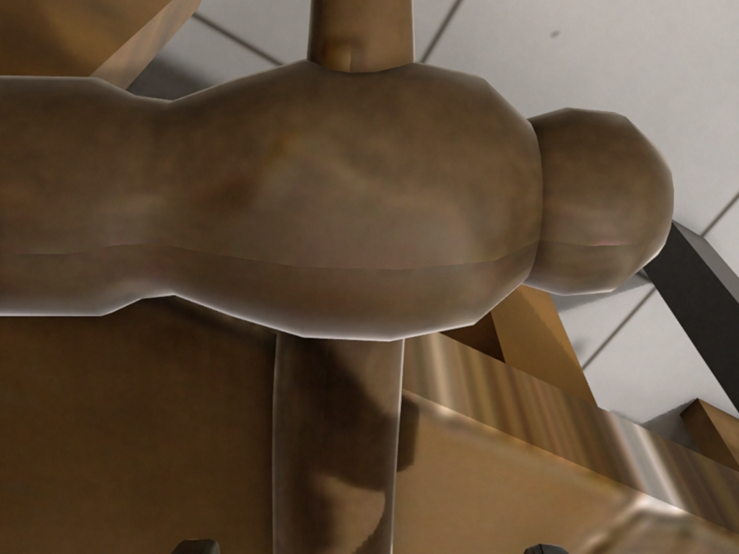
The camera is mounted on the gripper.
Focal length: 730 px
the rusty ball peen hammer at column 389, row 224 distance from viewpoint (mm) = 72
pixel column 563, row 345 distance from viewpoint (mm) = 279
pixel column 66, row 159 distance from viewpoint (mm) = 73
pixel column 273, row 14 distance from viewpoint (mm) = 510
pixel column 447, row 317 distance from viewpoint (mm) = 81
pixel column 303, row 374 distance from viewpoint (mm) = 96
